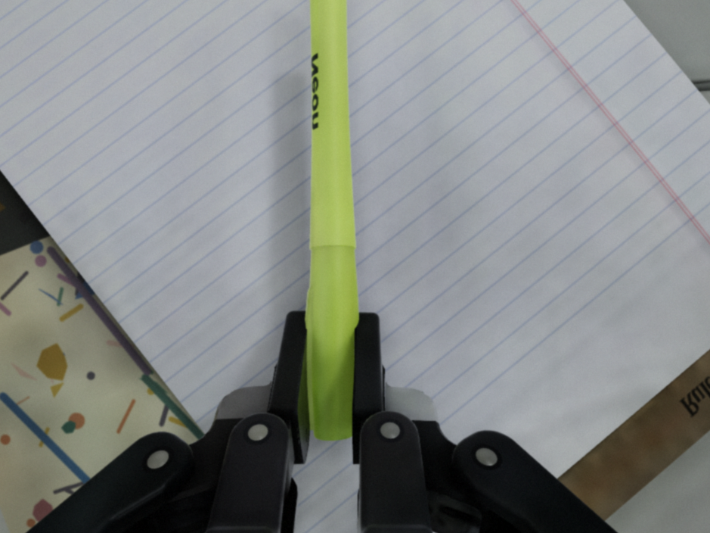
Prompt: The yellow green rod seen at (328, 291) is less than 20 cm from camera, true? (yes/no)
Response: yes

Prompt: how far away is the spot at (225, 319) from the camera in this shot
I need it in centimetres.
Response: 15.6 cm

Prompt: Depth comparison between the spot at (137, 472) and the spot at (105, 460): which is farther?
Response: the spot at (105, 460)

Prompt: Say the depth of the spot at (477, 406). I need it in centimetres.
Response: 15.7 cm

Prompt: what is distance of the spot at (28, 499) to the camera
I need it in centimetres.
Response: 15.7 cm

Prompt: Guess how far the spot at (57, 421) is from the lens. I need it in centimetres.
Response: 15.9 cm

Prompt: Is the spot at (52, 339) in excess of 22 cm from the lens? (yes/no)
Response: no

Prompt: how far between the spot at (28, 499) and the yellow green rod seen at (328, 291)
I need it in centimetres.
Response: 13.8 cm

